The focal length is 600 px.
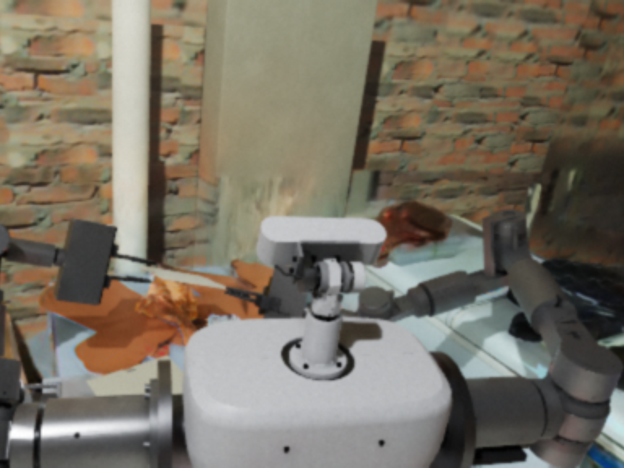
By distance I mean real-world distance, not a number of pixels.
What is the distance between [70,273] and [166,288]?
0.485 m

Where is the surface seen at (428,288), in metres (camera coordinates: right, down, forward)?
(0.226, 0.106, 1.167)

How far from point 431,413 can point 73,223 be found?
2.620 feet

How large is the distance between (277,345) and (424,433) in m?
0.204

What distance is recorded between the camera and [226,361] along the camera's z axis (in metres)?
0.702

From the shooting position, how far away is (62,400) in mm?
693

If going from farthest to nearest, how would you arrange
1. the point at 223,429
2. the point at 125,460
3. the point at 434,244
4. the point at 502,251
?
the point at 434,244 > the point at 502,251 > the point at 125,460 > the point at 223,429

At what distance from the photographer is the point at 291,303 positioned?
1219 mm

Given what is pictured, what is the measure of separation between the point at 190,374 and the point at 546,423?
0.495m

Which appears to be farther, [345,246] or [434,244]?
[434,244]

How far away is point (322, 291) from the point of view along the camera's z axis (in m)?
0.680

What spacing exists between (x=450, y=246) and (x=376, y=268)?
9.95 inches

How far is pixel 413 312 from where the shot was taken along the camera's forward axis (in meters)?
1.170

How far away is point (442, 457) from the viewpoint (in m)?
0.794

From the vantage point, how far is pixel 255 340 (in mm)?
752

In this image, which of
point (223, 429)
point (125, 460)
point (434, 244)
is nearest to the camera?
point (223, 429)

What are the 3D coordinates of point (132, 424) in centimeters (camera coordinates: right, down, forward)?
(-20.7, 22.0, 68.1)

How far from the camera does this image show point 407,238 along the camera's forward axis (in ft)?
5.550

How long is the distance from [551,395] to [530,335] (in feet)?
1.851

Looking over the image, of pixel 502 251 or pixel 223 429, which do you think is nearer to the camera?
pixel 223 429

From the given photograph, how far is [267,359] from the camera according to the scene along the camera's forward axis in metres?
0.716

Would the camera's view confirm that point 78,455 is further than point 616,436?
No

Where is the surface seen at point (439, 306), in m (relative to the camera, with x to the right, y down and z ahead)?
(0.247, 0.140, 1.164)
